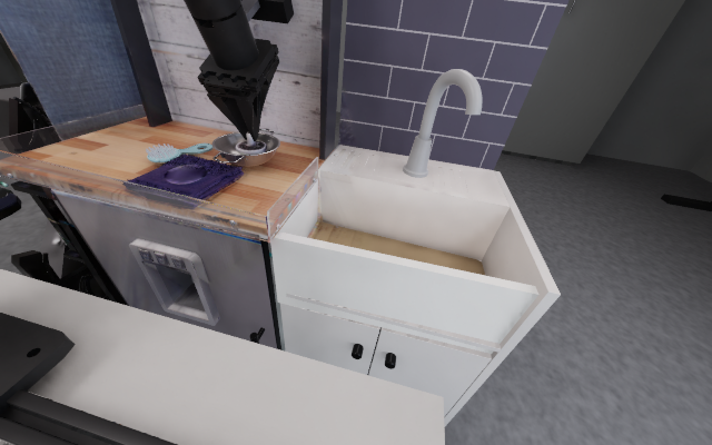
Q1. Compared with point x=278, y=258, is the light blue hairbrush at x=160, y=150 farther from the camera?
A1. yep

Q2. Point x=33, y=235 farther than point x=381, y=340 by? Measure in cm. Roughly is fine.
A2. The front-to-back separation from point x=381, y=340 back to point x=33, y=235 is 58 centimetres.

Q3. Which one is more in the foreground, point x=407, y=444 or point x=246, y=148?
A3. Between point x=407, y=444 and point x=246, y=148, the one more in the foreground is point x=407, y=444.

Q4. How distant is the silver metal container at x=273, y=141 from the light blue hairbrush at x=160, y=150? Measure in cm. Roughly is fine.
A4. As the crow flies, the light blue hairbrush at x=160, y=150 to the silver metal container at x=273, y=141 is 16 centimetres.

Q5. What's the camera depth reading for the silver metal container at x=273, y=141? Measure in cm. Roughly is fine.
A5. The camera sees the silver metal container at x=273, y=141 at a depth of 44 centimetres.

Q6. Which is further off, point x=530, y=345 or point x=131, y=146?
A6. Comparing how far point x=530, y=345 and point x=131, y=146 are from the camera, the farther is point x=530, y=345.

Q7. Say how far point x=381, y=340 is from point x=407, y=444. Measure in cm. Roughly is fine.
A7. Point x=381, y=340 and point x=407, y=444 are 22 centimetres apart.

